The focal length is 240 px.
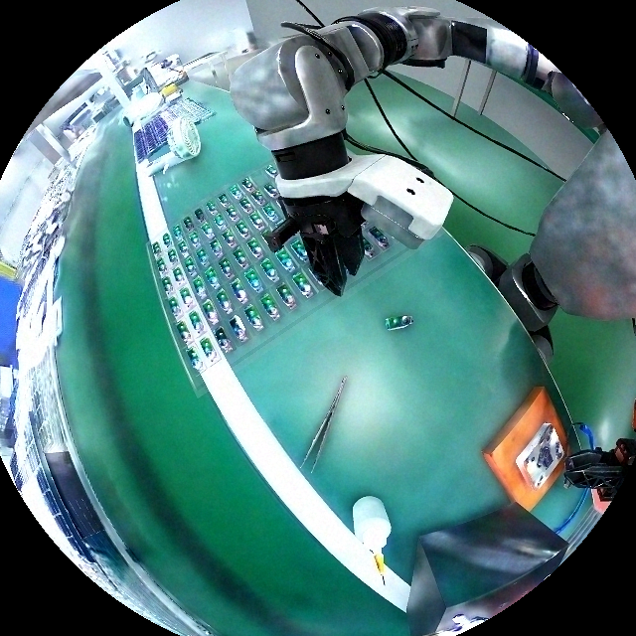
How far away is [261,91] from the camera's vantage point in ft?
0.27

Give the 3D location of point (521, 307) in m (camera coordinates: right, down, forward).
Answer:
(0.367, -0.019, 0.321)

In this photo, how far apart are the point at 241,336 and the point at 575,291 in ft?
1.49

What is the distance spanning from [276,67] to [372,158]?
8.2 centimetres

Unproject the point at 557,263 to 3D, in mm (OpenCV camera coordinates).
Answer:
(323, -73, 199)

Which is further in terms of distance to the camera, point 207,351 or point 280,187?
point 207,351

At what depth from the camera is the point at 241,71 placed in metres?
0.08

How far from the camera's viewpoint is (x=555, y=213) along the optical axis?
0.17 meters

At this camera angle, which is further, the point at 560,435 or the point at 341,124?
the point at 560,435

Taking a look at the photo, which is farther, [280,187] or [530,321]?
[530,321]

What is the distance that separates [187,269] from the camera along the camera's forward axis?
1.008 ft

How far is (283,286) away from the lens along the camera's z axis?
11.27 inches

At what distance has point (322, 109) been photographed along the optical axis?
94mm

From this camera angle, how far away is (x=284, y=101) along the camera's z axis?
3.42 inches

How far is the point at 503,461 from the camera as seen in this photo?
0.19 metres

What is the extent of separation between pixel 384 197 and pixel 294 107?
69mm
